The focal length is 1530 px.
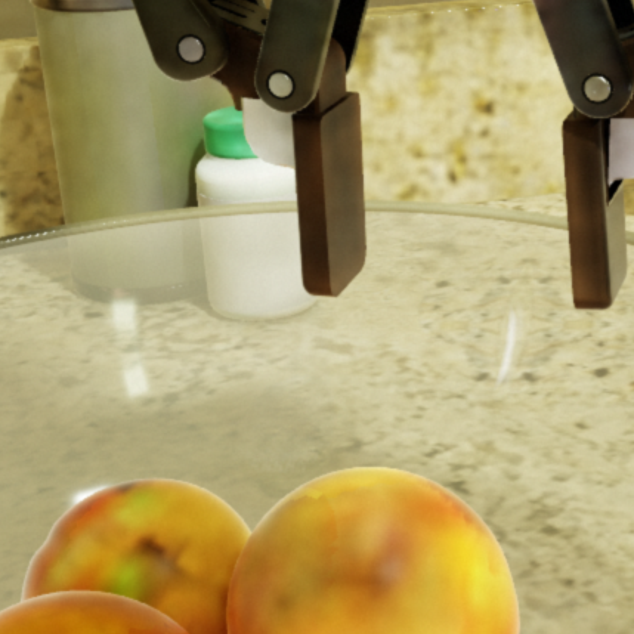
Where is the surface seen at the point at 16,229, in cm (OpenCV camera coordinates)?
(-14.4, -4.3, 75.8)

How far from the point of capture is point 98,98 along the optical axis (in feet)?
2.117

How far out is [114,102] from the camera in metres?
0.645

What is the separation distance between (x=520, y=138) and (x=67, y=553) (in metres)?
0.458

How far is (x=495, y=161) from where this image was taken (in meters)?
0.768

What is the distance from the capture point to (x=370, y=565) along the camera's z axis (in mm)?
320

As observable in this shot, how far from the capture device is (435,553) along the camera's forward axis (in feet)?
1.063

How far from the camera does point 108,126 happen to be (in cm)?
64.9

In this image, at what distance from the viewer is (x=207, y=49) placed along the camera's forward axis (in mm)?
292

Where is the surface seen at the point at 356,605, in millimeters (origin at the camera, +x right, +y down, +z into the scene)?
(8, 58, 317)

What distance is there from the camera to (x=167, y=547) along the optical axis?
1.165ft

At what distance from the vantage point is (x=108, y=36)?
0.634 m

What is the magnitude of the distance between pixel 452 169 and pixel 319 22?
1.611 feet

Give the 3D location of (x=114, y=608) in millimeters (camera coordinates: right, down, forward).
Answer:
(-39, 57, 313)
